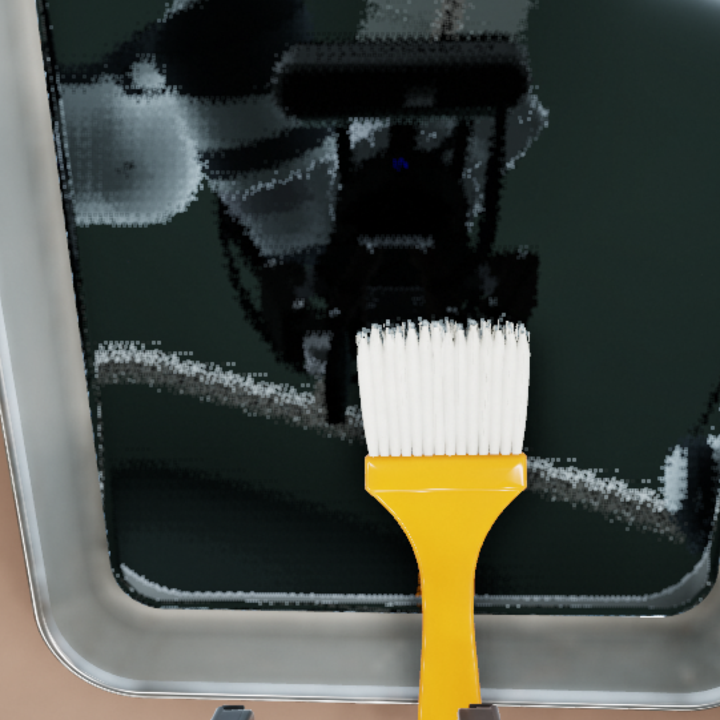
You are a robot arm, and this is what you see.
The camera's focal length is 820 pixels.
Q: is the point at (628,398) nearer to camera compared to the point at (132,706)
A: Yes
Q: The brush at pixel (419,411): more than 4in from the lens or not?
A: Yes
Q: What's the distance from my viewpoint to the point at (631,300)? Measure in inches. Digits only.
A: 8.4
